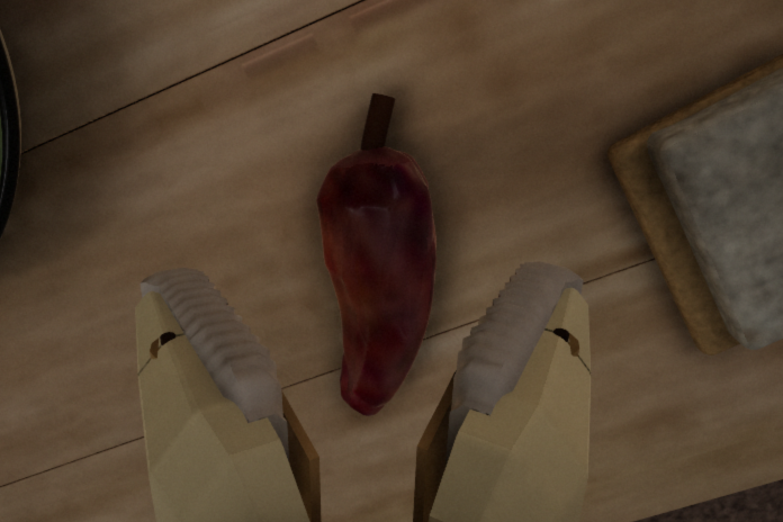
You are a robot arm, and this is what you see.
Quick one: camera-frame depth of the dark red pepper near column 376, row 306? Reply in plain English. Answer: The dark red pepper near column 376, row 306 sits 24.9 centimetres from the camera.
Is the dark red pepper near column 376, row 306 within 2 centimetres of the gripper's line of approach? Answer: no
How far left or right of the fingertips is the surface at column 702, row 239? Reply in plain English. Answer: To line the gripper up with the surface at column 702, row 239, it needs to move 13.8 centimetres to the right.
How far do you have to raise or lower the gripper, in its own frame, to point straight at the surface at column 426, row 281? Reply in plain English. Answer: For the arm to point straight at the surface at column 426, row 281, its up/down shift in the gripper's frame is 2.8 centimetres down.
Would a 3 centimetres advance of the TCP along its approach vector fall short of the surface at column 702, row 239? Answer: yes
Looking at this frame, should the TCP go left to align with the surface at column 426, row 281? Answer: no
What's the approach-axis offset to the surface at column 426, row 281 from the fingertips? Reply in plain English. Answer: Depth-wise, along the approach, the surface at column 426, row 281 lies in front of the fingers by 6.3 centimetres.
